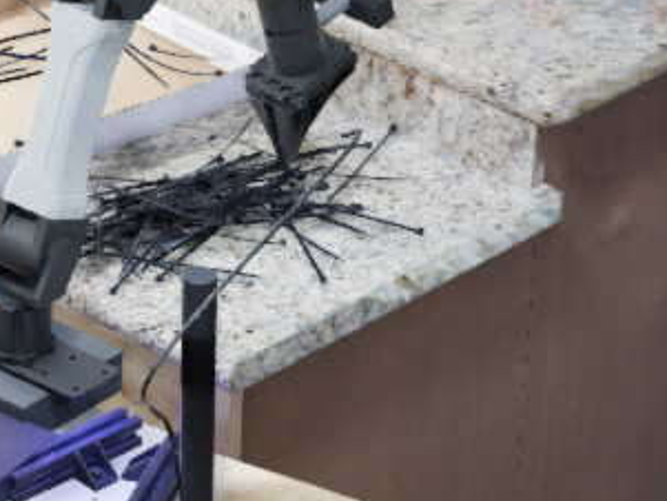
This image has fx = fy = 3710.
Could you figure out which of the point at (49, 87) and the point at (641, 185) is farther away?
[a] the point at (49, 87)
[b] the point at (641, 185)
b
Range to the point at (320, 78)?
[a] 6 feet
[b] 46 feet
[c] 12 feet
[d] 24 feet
c
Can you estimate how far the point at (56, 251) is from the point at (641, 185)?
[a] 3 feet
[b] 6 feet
a
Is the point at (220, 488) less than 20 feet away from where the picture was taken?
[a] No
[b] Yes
b
